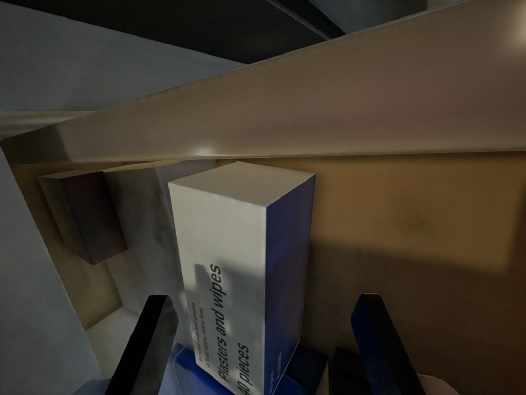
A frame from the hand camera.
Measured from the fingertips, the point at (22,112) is 12.1 centimeters away.
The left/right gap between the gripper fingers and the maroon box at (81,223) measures 12.4 centimeters to the left.
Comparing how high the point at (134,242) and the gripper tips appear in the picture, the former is higher.
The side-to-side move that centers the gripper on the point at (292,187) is 1.3 centimeters to the right.
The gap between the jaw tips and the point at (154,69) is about 13.0 centimeters.
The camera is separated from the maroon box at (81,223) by 15.3 centimeters.
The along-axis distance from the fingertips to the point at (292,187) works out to 2.5 centimeters.
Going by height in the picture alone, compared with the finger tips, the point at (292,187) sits higher.
